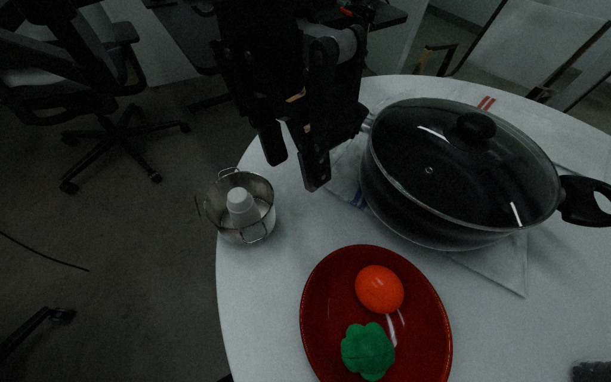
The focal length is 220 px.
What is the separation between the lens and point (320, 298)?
27.5 cm

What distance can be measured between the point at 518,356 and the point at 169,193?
137.6cm

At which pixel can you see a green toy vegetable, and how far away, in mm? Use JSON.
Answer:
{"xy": [372, 357], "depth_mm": 207}

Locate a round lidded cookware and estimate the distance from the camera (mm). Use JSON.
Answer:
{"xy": [463, 163], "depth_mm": 263}

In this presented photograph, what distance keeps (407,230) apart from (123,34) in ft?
4.68

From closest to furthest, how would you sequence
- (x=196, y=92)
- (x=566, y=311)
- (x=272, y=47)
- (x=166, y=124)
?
1. (x=272, y=47)
2. (x=566, y=311)
3. (x=166, y=124)
4. (x=196, y=92)

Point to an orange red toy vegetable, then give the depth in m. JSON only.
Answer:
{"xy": [383, 298], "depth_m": 0.248}

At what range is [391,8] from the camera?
63.1 centimetres

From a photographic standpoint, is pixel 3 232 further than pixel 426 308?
Yes

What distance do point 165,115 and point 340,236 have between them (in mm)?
1714

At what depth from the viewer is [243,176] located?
0.33 m

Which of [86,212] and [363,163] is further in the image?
[86,212]

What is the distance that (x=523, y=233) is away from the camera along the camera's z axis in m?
0.35

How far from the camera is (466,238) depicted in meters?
0.27

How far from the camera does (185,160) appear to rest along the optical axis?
4.343ft

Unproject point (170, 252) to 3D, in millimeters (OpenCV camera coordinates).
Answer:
(-623, 285, 1008)

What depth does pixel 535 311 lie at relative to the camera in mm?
291

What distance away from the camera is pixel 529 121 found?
0.52 metres

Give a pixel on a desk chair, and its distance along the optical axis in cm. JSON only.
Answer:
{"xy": [17, 83], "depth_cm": 84.8}

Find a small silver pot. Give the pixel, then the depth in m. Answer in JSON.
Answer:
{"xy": [246, 180], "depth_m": 0.337}

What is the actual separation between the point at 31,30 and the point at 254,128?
4.024 ft

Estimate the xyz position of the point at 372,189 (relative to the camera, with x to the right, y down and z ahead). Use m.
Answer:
(0.097, -0.002, 0.317)

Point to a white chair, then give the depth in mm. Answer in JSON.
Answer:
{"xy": [523, 31], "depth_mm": 1076}
